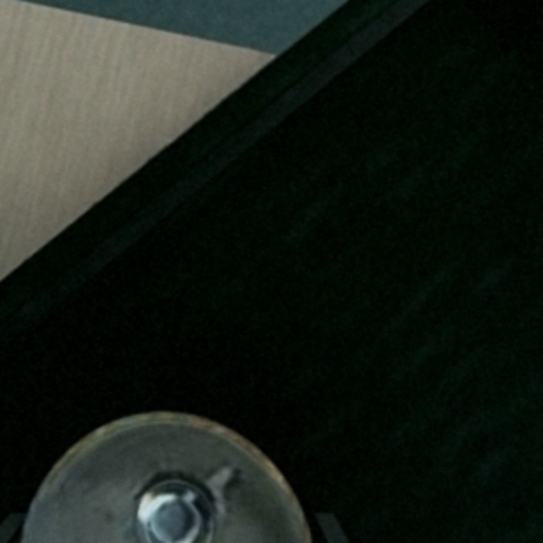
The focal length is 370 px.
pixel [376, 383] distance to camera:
5.7 inches
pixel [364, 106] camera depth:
5.7 inches
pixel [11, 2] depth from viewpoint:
5.0 inches
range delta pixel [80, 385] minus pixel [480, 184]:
-1.1 inches
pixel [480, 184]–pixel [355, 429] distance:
4.0 inches
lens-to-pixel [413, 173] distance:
5.9 inches
